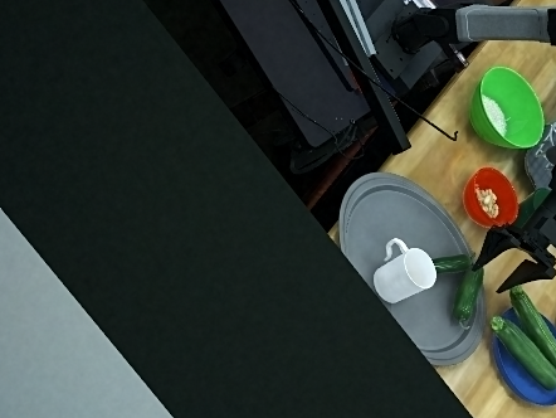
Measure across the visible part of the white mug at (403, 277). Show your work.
Physical span: about 10.5 cm
Opposite edges: (391, 303), (417, 248)
Span in pixels = sqrt((417 - 391)^2 + (303 - 248)^2) = 61 px
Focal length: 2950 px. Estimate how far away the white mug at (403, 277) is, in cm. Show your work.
Depth = focal length * physical span / span in pixels = 2950 * 10.5 / 61 = 507.8 cm
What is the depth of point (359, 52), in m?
4.50
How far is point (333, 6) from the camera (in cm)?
449.6
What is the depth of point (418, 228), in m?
5.11
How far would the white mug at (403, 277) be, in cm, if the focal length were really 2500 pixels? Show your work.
Depth = focal length * physical span / span in pixels = 2500 * 10.5 / 61 = 430.3 cm
